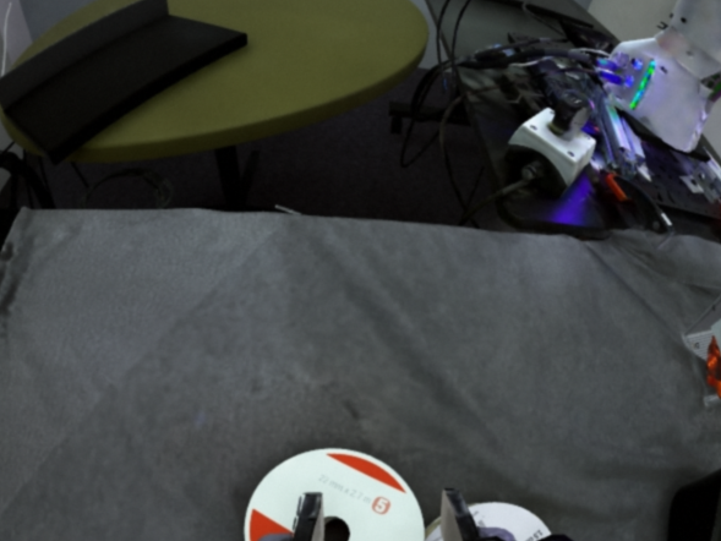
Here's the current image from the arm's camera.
Input: Distance of the surface at [298, 459] from the lens?
(1) 134 mm (2) 86 mm (3) 210 mm
Output: (3)
Input: what depth is the black rectangular slab at [83, 81] at
(1) 455 mm (2) 855 mm
Output: (1)
Input: distance from camera to the surface at [81, 328]?
(1) 264 mm (2) 150 mm
Output: (1)
Input: Quick one: the surface at [407, 268] nearer the lens than the surface at [78, 413]?
(1) Yes (2) No
Output: (2)
